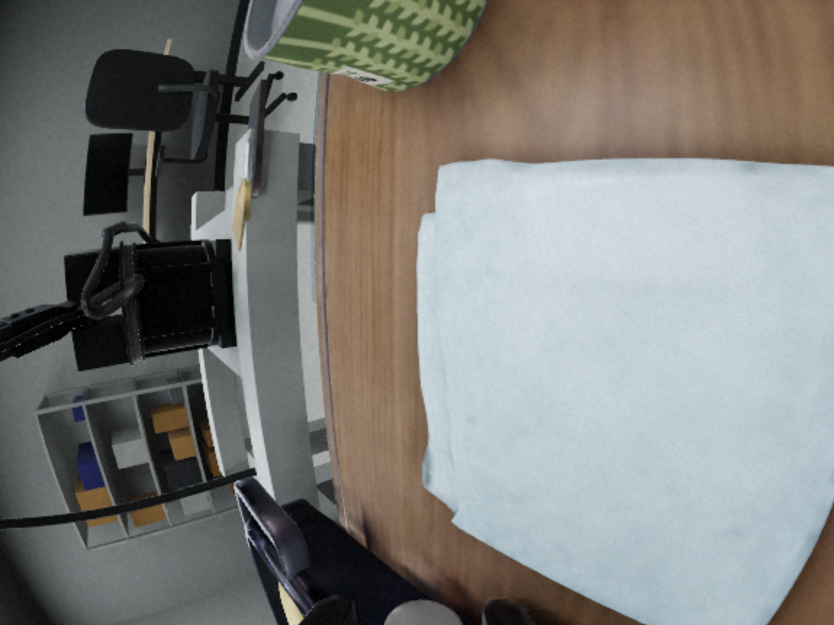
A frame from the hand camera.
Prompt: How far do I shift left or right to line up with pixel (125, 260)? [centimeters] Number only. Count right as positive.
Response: -22.1

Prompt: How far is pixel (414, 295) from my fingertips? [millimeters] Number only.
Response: 109

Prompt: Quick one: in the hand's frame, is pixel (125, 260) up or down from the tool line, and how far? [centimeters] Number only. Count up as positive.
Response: 14.7

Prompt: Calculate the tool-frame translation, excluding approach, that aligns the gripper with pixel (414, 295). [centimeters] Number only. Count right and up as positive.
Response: (-0.2, 10.6)

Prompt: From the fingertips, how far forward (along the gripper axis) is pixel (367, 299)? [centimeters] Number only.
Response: 4.2

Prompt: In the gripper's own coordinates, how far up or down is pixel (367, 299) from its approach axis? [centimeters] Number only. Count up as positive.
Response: 10.6

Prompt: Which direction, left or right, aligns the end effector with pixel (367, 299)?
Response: left

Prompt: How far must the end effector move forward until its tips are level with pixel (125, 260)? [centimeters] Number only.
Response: 11.2

